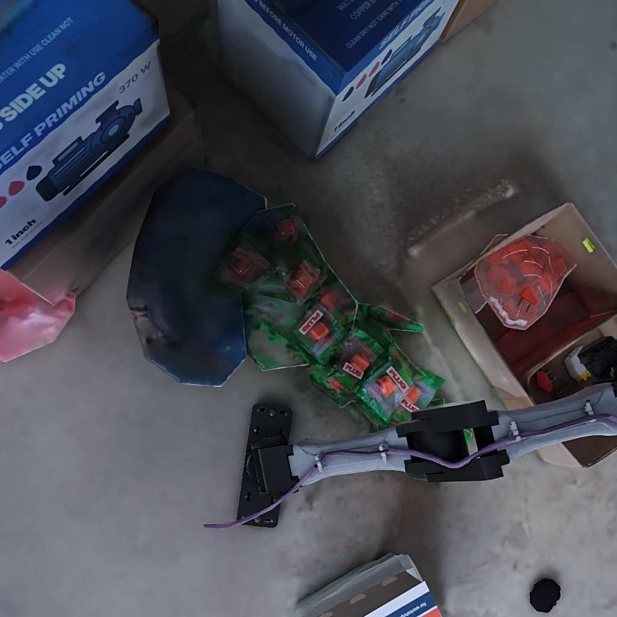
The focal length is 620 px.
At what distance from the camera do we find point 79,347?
3.453 feet

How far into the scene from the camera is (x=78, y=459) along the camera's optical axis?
1.020 m

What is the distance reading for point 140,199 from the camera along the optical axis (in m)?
0.993

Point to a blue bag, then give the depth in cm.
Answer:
(167, 259), 95.3 cm

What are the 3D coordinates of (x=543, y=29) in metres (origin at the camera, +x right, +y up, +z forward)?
(0.493, 0.583, 1.290)

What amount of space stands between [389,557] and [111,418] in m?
0.520

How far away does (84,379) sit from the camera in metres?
1.044

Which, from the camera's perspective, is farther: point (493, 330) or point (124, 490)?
point (493, 330)

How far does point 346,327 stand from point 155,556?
0.489 metres

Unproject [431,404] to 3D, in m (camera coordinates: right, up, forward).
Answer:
(0.215, -0.167, 1.079)

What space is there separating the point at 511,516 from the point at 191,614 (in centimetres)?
57.4

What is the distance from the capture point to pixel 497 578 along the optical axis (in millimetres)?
1073

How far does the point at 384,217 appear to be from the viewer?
116.7cm

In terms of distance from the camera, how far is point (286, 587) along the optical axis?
40.39 inches

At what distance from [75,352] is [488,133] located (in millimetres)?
886

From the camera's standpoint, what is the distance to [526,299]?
110.6 cm

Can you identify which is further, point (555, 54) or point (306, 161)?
point (555, 54)
